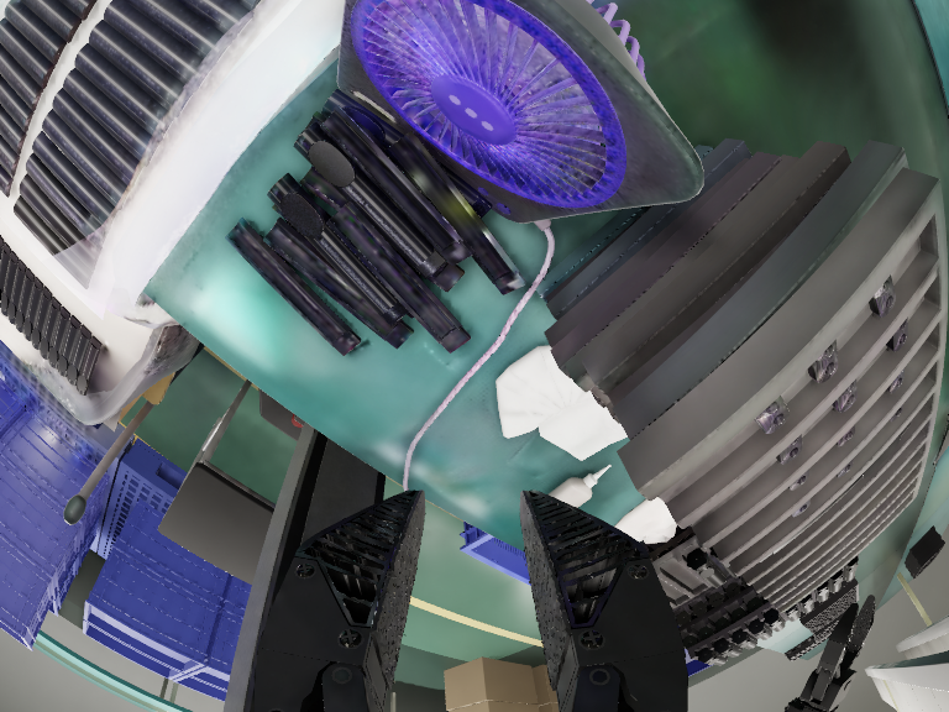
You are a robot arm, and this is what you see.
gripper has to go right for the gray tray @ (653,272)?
yes
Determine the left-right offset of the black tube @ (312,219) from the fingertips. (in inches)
left 4.2in
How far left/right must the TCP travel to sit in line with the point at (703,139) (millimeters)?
right 175mm
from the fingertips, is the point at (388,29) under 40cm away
yes
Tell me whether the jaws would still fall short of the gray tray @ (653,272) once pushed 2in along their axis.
yes
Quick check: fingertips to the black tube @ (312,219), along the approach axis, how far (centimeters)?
14.4cm
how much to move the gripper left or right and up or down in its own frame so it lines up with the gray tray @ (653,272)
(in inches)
right 3.7in, up 2.9in
